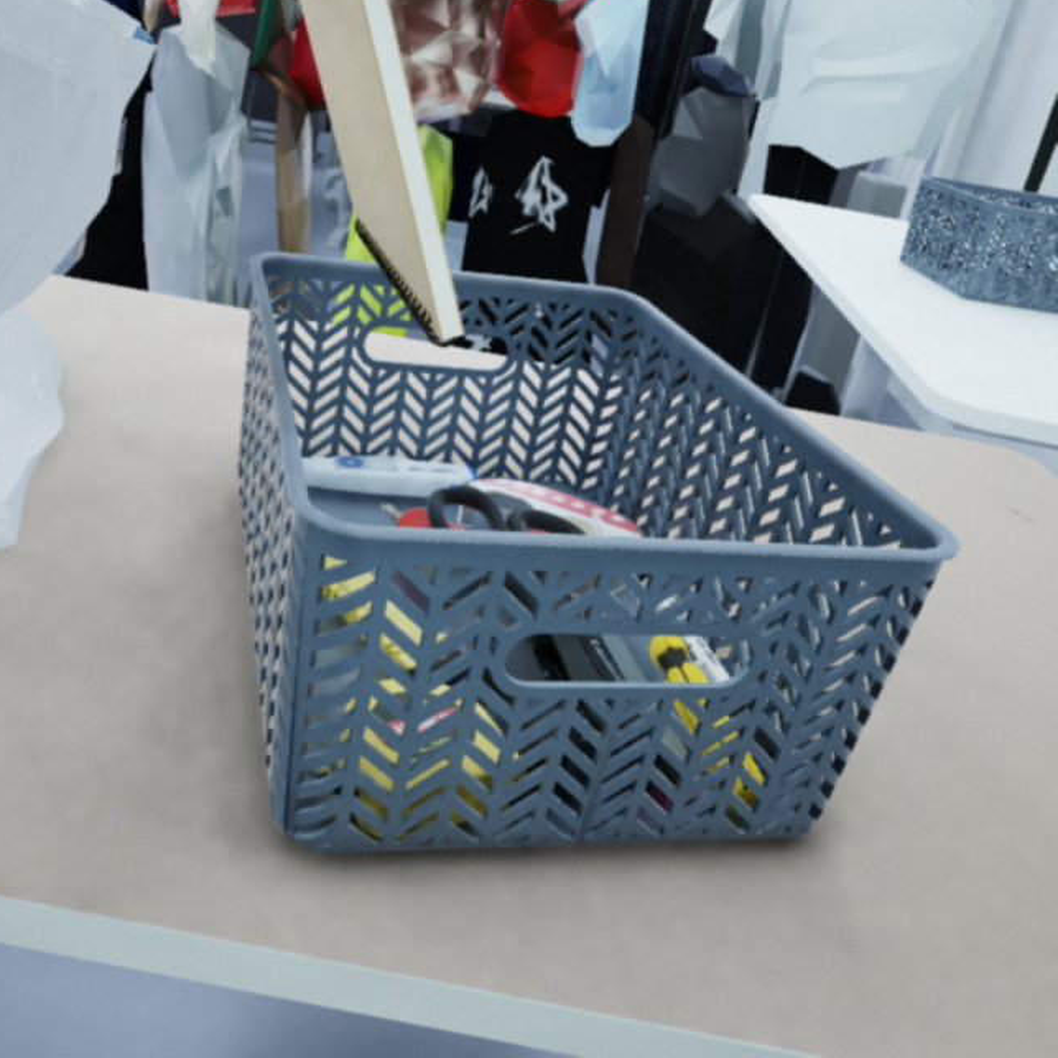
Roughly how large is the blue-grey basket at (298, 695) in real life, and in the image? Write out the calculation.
Real size: about 24.6 cm
Edge pixels: (247, 554), (950, 531)
Size in the image = sqrt((950 - 247)^2 + (554 - 531)^2) = 703 px
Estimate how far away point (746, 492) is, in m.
0.47
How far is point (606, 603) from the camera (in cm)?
32.2
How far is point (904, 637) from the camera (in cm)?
36.2
